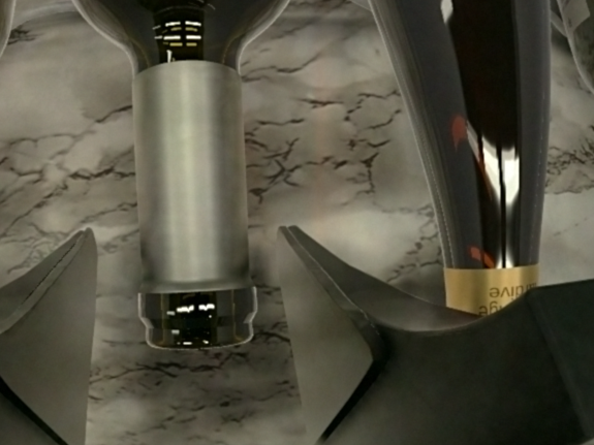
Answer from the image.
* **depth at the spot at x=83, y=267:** 12.3 cm
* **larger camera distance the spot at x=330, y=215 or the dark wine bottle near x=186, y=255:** the spot at x=330, y=215
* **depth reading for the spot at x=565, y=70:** 20.5 cm
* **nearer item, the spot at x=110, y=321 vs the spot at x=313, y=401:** the spot at x=313, y=401
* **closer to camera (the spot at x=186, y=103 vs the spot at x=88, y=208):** the spot at x=186, y=103
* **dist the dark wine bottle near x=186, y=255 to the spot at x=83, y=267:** 3.3 cm
